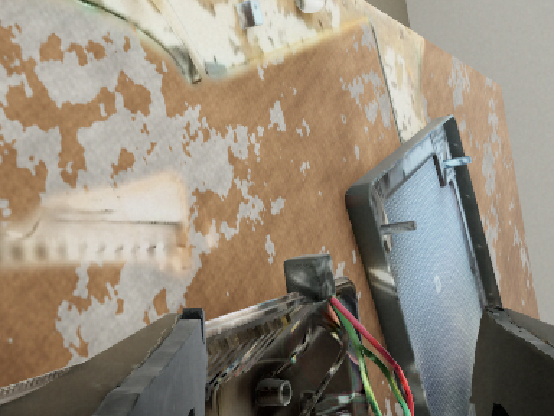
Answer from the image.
Q: Which is at less depth: the small rectangular block at (250, 7) or the surface at (462, 354)?
A: small rectangular block at (250, 7)
Q: Estimate the real-world distance between the small rectangular block at (250, 7) and the surface at (515, 322). Answer in mm. Leave out the unit.
A: 378
Q: Guess how far the surface at (237, 384) is from the lens. Answer in mm. Leave out the unit.
A: 357
Q: Camera-wise, the surface at (90, 386) or the surface at (374, 239), which is closer?
A: surface at (90, 386)
Q: ok so the surface at (515, 322) and the surface at (25, 390), which one is further away from the camera in this shot
A: surface at (25, 390)
